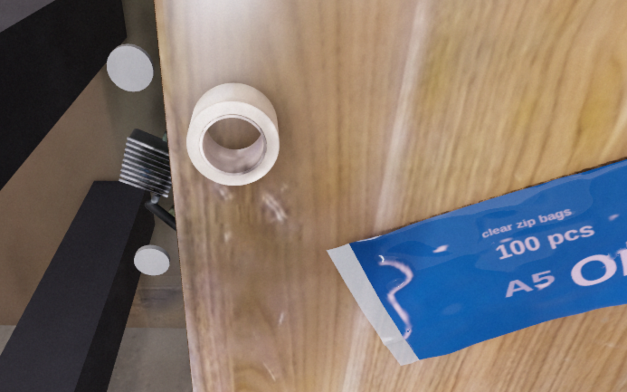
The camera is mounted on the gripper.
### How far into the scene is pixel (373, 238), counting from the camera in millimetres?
263 mm

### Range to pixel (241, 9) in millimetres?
195 mm

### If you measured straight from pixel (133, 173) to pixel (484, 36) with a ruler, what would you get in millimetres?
692 mm

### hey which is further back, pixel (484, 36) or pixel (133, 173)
pixel (133, 173)

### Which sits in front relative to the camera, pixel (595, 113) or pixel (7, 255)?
pixel (595, 113)

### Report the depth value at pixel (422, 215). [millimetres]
262 mm

